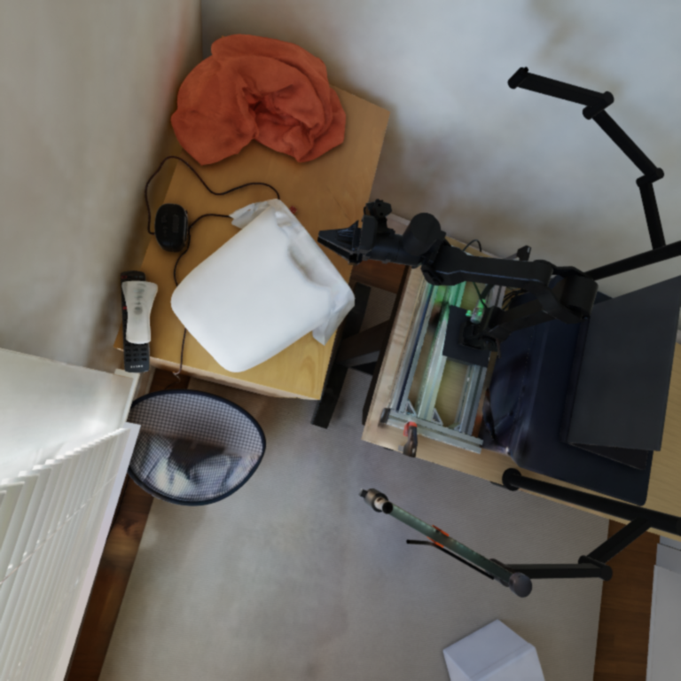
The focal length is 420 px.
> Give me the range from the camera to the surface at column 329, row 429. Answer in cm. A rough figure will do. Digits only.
177
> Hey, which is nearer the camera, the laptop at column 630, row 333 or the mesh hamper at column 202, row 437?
laptop
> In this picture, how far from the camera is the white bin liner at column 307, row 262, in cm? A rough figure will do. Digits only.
82
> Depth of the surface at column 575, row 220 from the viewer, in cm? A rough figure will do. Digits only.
152
